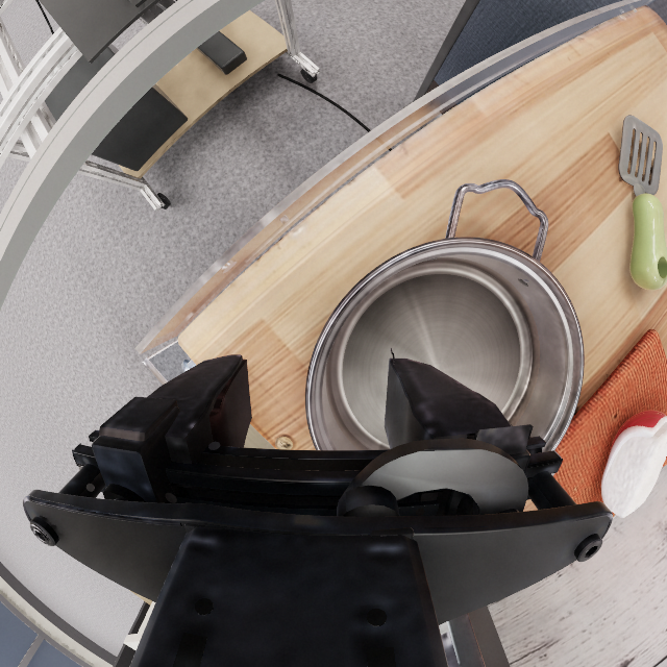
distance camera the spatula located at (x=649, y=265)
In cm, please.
9.9 cm.
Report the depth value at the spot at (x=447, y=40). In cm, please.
34.3 cm.
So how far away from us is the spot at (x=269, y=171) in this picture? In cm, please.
66.2 cm.
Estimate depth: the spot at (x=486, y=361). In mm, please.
125 mm.
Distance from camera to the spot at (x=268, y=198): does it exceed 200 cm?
No.
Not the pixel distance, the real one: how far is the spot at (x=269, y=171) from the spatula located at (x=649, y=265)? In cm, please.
70.8 cm.
